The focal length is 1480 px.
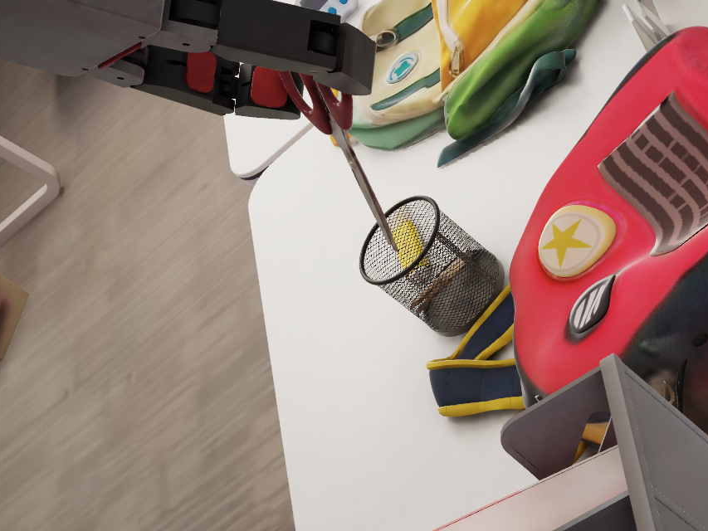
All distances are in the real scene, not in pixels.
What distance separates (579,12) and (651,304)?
52.4cm

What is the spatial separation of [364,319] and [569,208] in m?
0.365

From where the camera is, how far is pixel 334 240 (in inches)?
60.42

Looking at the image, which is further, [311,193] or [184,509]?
[184,509]

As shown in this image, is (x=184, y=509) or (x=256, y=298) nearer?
(x=184, y=509)

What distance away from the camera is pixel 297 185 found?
65.03 inches

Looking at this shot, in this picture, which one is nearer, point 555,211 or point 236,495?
point 555,211

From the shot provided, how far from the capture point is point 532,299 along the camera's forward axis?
1.102m

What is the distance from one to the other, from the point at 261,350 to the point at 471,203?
1.558 m

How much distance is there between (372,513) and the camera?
1252mm

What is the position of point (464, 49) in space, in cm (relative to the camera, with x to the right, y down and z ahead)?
(11.0, -21.5, 147.0)

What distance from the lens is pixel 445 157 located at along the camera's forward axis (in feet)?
4.812

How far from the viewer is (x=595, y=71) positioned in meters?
1.376

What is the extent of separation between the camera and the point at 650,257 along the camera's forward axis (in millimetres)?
1005

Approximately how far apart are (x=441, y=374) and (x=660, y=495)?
0.593 metres

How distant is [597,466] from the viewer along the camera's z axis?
0.713 metres

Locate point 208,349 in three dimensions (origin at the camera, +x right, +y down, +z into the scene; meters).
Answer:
(-0.300, 0.174, 3.055)
